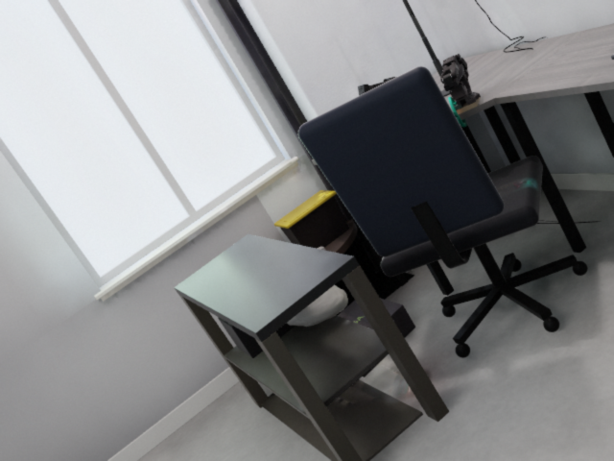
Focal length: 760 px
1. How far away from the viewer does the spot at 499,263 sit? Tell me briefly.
That's 10.9 feet.
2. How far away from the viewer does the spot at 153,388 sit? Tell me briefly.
That's 11.6 feet.
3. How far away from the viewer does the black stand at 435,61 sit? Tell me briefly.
That's 10.4 feet.
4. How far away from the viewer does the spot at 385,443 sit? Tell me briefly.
That's 8.5 feet.
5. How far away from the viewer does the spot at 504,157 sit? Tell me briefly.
That's 12.8 feet.
